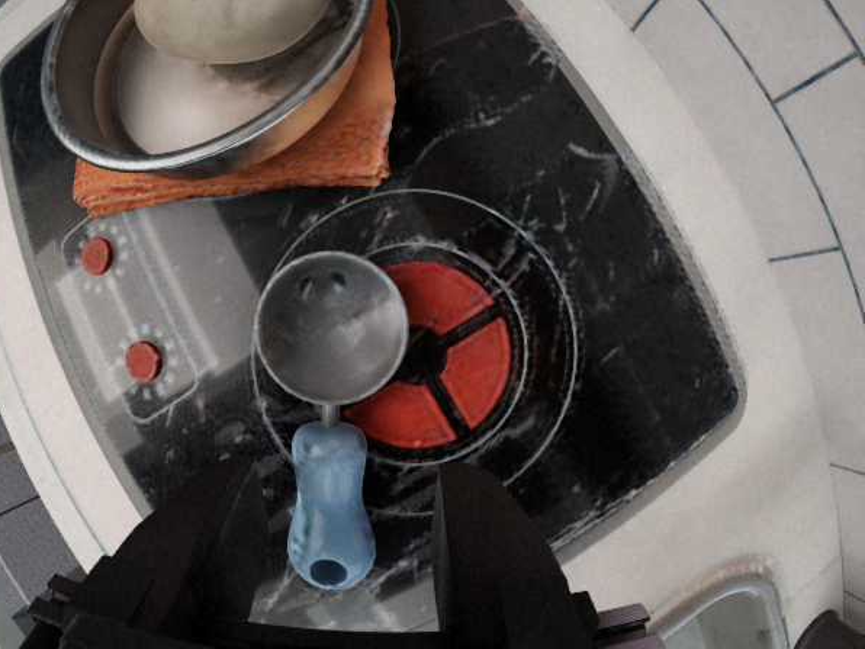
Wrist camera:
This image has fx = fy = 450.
To center the gripper on the blue handled utensil seen at [305, 321], go left or right? Answer: I'm going with left.
To center the gripper on the spot at pixel [216, 320], go left or right? Answer: I'm going with left.
To center the gripper on the spot at pixel [729, 305], go left or right? Answer: I'm going with right.
Estimate how much forward motion is left before the fingertips come level with the blue handled utensil seen at [305, 321]. (Unit: centimeters) Answer: Estimated 3.4 centimeters.
Work out how far the spot at pixel [729, 305] is from the camera's viewpoint. (Unit: centimeters) Answer: Maybe 12.7 centimeters.
